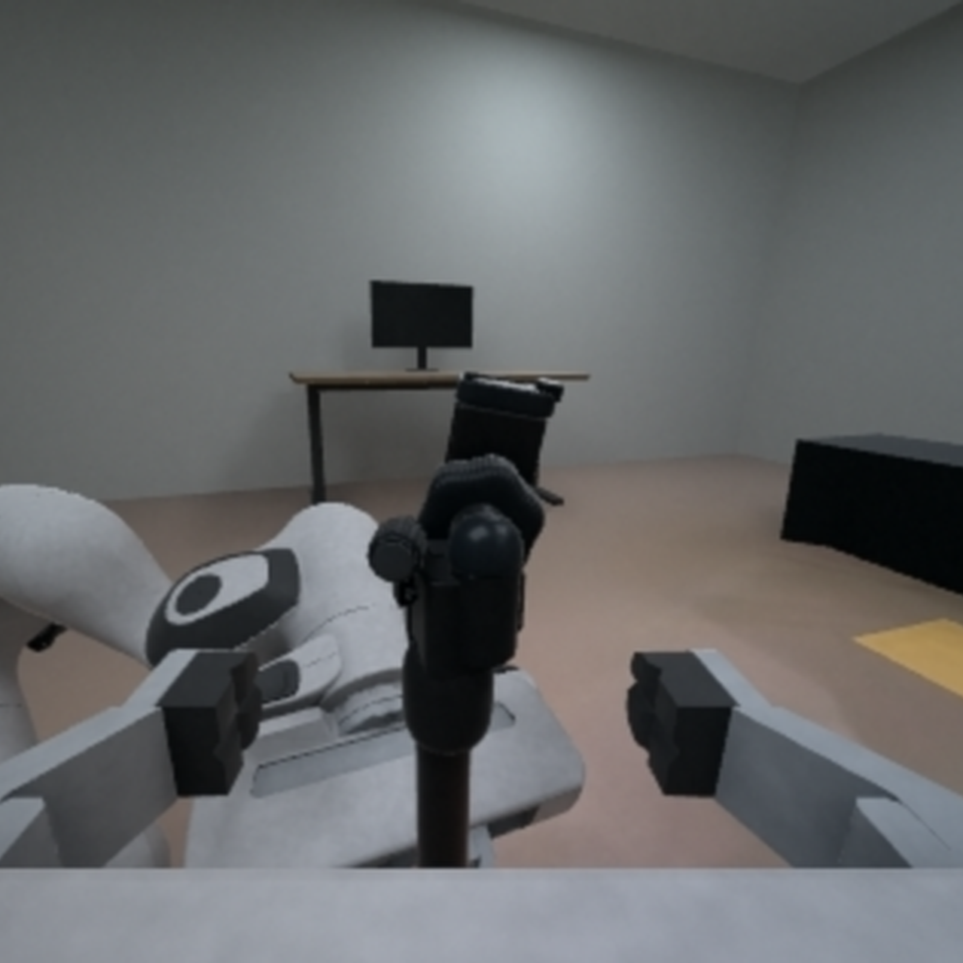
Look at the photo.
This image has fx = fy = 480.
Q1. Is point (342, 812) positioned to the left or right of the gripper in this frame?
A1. Left

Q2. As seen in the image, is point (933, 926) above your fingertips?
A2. No

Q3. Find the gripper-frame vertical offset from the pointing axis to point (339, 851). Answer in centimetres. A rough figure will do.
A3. Down 15 cm

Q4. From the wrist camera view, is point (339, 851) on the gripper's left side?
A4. Yes

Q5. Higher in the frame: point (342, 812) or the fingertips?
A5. The fingertips

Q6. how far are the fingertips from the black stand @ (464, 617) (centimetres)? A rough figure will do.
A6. Approximately 5 cm

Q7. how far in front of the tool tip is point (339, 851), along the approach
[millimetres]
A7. Approximately 84 mm

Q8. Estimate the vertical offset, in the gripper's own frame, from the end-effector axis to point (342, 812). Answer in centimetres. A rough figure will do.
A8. Down 15 cm

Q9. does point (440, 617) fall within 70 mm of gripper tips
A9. Yes

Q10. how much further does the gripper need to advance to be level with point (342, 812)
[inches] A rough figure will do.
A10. Approximately 4 in

